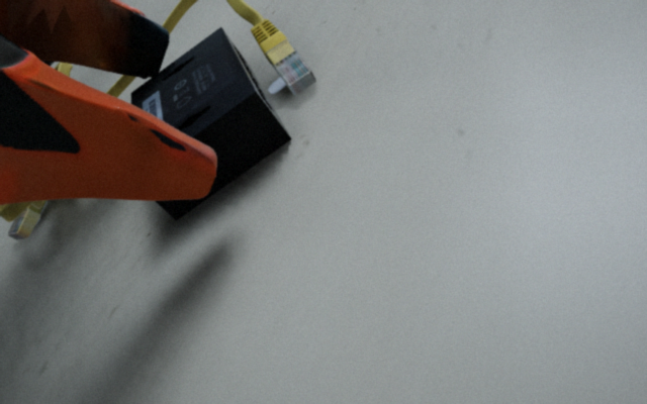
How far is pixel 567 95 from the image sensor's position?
5.32 inches

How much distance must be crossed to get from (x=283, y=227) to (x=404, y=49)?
8.2 centimetres

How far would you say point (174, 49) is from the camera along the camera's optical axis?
1.105 feet

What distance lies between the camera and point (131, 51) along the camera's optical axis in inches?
9.33

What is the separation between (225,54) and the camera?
0.21 metres

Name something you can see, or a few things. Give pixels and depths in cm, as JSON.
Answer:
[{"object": "yellow ethernet cable", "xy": [274, 43], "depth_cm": 21.3}]

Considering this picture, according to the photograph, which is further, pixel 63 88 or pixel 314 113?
pixel 314 113

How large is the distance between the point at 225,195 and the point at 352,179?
0.05m

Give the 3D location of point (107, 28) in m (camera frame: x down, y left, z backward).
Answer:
(-0.075, 0.094, -0.230)

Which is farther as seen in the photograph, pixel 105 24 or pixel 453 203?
pixel 105 24

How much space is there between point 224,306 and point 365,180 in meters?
0.05

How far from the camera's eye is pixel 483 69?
16.0 cm

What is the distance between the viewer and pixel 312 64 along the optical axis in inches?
8.74

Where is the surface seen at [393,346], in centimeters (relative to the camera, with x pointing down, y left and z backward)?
(3.1, -1.5, -11.3)

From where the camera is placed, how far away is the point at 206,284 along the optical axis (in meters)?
0.16

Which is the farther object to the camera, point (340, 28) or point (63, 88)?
point (340, 28)

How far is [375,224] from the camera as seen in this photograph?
0.14 m
